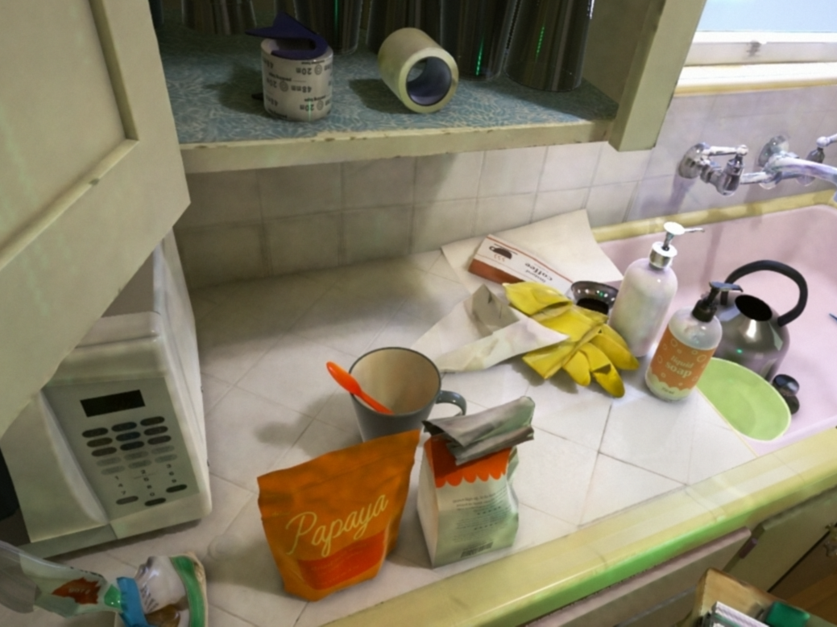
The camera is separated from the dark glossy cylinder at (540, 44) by 600 millimeters.
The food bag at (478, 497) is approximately 95 millimeters in width.
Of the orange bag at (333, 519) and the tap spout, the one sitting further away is the tap spout.
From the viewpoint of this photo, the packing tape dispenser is 459 millimeters away.
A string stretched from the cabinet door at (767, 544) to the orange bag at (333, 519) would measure 732 millimeters.
